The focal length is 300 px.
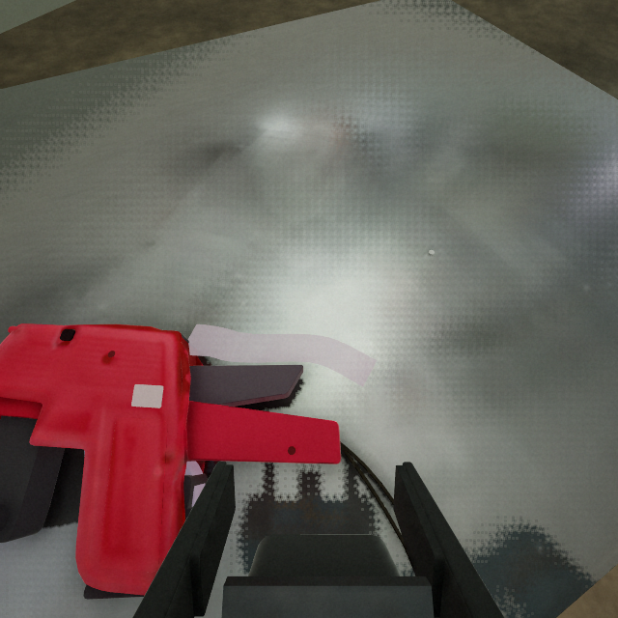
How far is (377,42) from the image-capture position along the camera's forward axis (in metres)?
0.466

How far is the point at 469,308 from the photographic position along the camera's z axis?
0.260m

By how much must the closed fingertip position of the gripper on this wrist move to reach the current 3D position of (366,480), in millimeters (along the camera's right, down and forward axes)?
(35, 33, 62)

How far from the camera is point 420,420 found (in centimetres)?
21.9

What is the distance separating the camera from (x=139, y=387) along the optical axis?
7.39 inches

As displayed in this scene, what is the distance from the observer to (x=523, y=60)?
17.55 inches

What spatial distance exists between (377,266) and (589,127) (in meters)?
0.357

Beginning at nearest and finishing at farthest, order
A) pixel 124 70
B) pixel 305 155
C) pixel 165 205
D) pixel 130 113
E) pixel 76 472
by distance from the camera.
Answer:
pixel 76 472, pixel 165 205, pixel 305 155, pixel 130 113, pixel 124 70

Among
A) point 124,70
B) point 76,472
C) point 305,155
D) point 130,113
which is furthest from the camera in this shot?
point 124,70

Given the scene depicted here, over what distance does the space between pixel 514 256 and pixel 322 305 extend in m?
0.193

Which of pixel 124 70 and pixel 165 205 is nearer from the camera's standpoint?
pixel 165 205

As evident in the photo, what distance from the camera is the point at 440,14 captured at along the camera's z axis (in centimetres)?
51.2

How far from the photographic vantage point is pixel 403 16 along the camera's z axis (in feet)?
1.661

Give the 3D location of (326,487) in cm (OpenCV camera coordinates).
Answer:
(1.2, 11.9, 20.0)

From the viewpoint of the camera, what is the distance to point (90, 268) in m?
0.276

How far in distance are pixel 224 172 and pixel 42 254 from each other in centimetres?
19.5

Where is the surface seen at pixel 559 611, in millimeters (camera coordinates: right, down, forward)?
(145, 176, 173)

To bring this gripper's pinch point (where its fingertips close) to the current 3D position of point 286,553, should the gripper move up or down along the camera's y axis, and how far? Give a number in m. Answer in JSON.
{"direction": "up", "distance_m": 0.038}

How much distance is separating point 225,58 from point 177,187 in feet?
0.884

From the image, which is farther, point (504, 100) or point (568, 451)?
point (504, 100)

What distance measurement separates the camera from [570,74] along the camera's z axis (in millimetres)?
429

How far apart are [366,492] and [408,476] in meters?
0.095

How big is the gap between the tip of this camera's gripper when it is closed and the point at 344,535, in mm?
84

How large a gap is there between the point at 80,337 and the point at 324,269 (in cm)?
19.4

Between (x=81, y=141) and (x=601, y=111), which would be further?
(x=601, y=111)

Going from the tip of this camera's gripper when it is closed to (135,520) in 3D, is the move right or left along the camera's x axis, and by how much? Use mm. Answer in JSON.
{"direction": "left", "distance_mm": 94}

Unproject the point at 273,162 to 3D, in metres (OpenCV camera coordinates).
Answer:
(-0.040, -0.168, 0.342)
